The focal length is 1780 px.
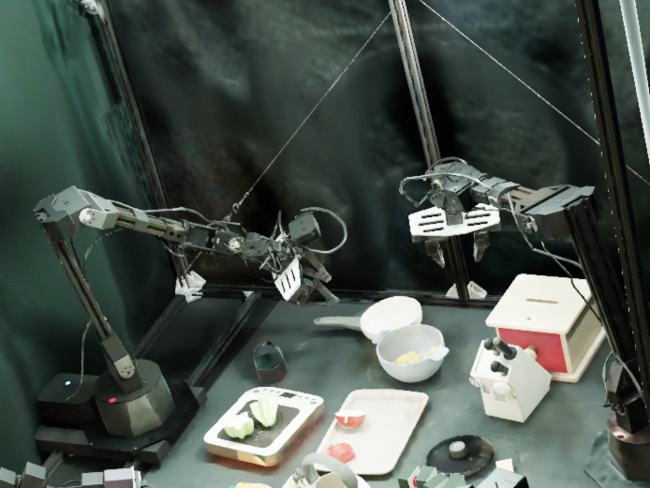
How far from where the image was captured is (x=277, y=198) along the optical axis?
3.33m

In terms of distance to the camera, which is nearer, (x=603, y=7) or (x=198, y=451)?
(x=603, y=7)

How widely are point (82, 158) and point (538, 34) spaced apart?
2.820 feet

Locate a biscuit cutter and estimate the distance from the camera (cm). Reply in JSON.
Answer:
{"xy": [273, 360], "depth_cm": 324.3}

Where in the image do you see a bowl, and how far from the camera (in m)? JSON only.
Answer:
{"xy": [408, 337], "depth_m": 3.171}

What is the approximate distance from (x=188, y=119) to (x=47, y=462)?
0.69m

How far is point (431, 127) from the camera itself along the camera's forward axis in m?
3.09

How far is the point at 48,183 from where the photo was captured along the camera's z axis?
3155mm

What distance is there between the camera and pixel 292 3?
10.077 feet

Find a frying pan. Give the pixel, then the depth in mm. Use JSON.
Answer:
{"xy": [387, 317], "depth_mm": 3294}

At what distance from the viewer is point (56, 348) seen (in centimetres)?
322.1

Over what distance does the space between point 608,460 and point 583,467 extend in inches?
1.54

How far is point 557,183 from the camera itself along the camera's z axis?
3064 mm

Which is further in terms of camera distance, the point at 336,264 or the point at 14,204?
the point at 336,264

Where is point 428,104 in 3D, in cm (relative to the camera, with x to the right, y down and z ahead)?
(17.8, -24.0, 306.9)

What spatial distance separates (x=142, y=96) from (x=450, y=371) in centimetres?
77.9

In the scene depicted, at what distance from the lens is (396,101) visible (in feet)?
10.18

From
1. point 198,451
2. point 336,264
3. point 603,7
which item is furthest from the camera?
point 336,264

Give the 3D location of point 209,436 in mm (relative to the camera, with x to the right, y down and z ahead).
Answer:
(-199, 331, 3053)

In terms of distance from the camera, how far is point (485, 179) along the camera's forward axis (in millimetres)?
2804
